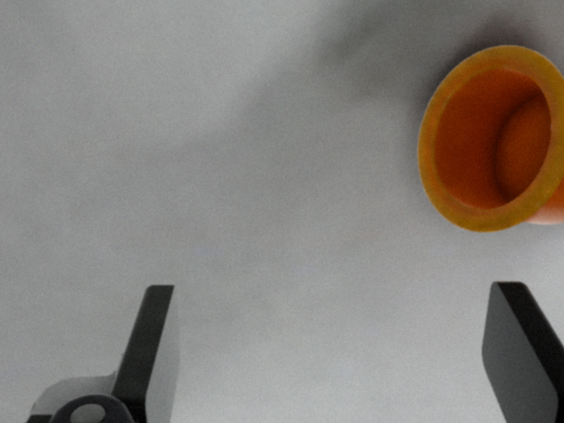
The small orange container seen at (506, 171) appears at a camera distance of 22.5 cm.
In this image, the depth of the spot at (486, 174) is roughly 22.6 cm.
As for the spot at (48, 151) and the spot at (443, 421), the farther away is the spot at (443, 421).
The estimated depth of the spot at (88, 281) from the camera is 26.4 cm.
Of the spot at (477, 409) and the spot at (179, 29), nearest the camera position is the spot at (179, 29).
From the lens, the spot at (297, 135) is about 23.3 cm away.
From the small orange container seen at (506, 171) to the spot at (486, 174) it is 0.6 cm.
